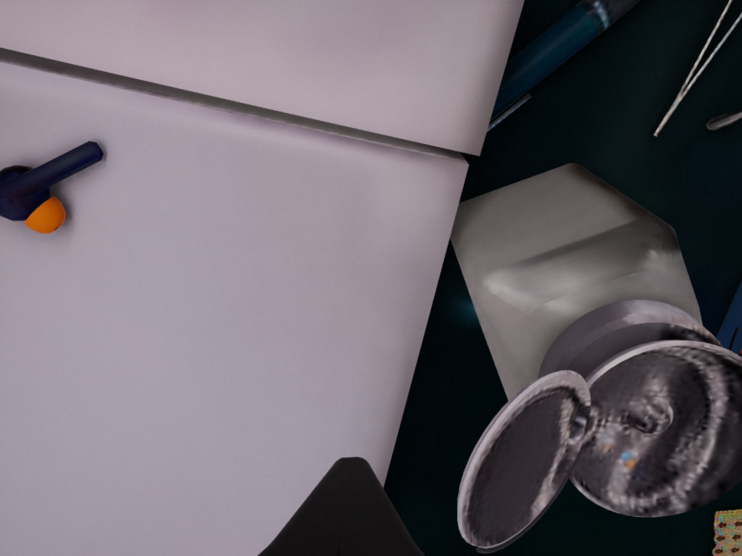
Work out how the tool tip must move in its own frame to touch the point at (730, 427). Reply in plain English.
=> Shift 8.2 cm right, 1.4 cm down and 3.8 cm forward.
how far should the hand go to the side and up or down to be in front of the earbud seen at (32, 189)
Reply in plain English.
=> That's 9.2 cm left and 2.7 cm up.
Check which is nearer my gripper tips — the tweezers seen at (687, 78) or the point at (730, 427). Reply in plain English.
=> That's the point at (730, 427).
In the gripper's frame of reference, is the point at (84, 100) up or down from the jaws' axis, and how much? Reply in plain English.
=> That's 5.0 cm up, gripper frame.
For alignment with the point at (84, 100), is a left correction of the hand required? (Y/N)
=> Y.
